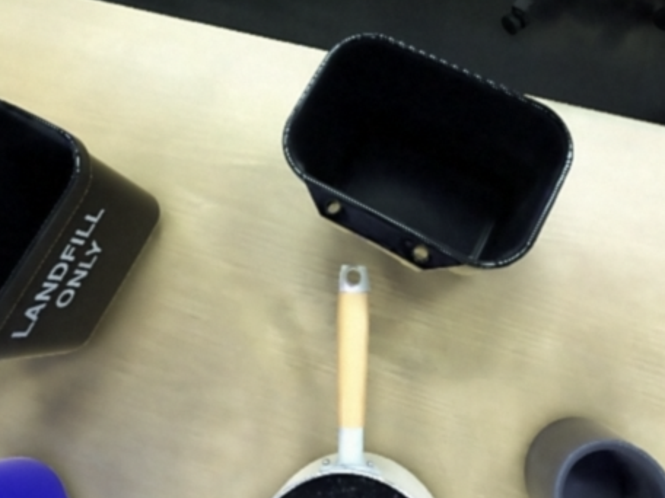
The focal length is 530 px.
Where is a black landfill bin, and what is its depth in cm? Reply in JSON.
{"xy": [40, 252], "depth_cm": 37.8}
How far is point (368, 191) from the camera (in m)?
0.533
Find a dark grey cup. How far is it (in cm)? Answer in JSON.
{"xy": [604, 482], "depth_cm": 44.5}
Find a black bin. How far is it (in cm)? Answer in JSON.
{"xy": [461, 143], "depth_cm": 49.2}
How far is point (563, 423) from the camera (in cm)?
44.8
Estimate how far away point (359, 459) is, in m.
0.403
